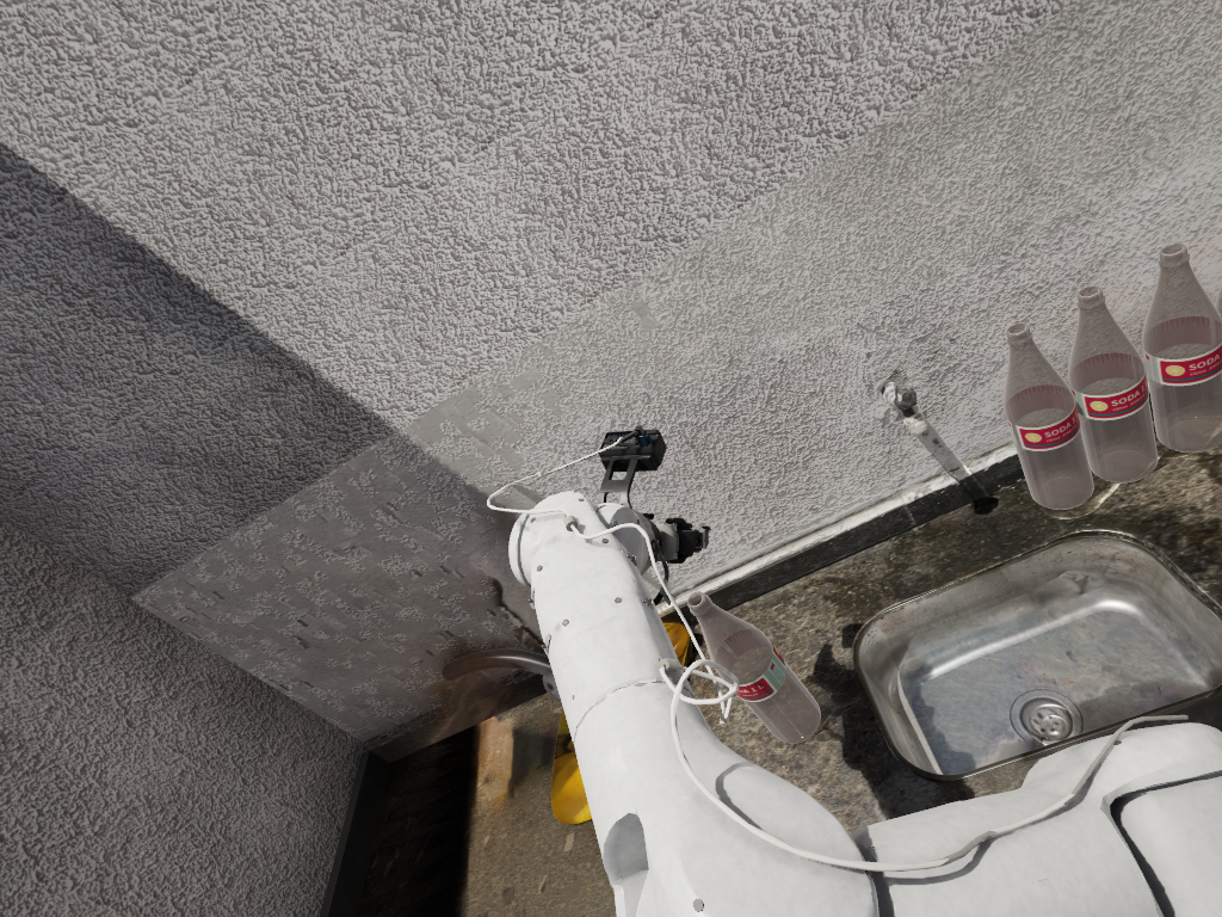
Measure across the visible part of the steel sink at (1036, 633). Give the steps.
True size ≈ 27.5 cm
Opposite edges: (1010, 556), (1073, 742)
Size in pixels = √((1073 − 1010)² + (742 − 556)²) = 196 px
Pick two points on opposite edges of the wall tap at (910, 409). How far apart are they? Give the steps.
True size ≈ 8.9 cm
Opposite edges: (889, 382), (926, 430)
Size in pixels = √((926 − 889)² + (430 − 382)²) = 61 px
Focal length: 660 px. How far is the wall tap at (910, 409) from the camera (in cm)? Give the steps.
Distance = focal length × true size / size in pixels = 660 × 8.9 / 61 = 96.3 cm
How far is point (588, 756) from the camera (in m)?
0.38
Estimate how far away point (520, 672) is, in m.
1.30
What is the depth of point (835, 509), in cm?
110.3
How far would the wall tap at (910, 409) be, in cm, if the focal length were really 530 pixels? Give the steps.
Distance = focal length × true size / size in pixels = 530 × 8.9 / 61 = 77.3 cm
